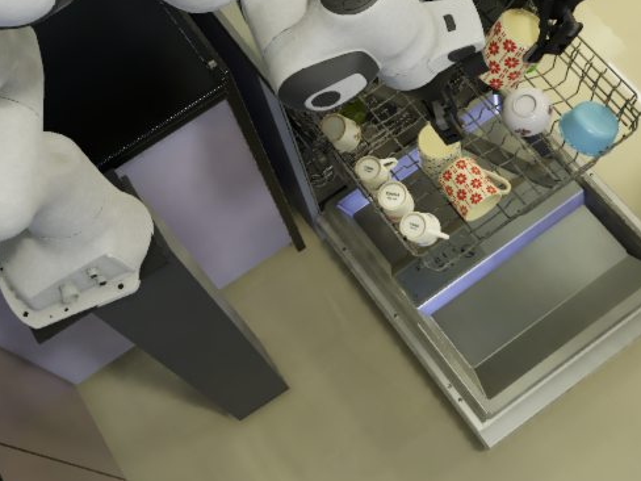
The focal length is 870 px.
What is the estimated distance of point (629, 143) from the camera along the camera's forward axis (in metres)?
2.19

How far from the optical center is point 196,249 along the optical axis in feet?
6.15

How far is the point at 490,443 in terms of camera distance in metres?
1.82

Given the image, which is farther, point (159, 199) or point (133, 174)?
point (159, 199)

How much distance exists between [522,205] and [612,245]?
21.7 cm

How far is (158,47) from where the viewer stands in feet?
4.78

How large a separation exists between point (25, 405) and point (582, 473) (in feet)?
3.90

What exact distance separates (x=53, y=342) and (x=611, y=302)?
119.4 centimetres

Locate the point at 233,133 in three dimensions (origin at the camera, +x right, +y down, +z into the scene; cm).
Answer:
(-16.0, -19.6, 159.4)

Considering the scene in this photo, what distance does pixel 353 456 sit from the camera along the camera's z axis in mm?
2006

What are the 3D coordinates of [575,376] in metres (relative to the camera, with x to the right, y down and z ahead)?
(0.545, 0.290, 1.849)

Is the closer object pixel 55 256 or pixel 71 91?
pixel 55 256

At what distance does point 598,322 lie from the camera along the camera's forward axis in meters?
1.86

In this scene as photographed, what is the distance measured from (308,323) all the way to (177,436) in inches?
16.12

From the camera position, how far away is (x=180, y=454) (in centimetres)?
206.3

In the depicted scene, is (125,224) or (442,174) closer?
(125,224)

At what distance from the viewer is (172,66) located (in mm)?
1439
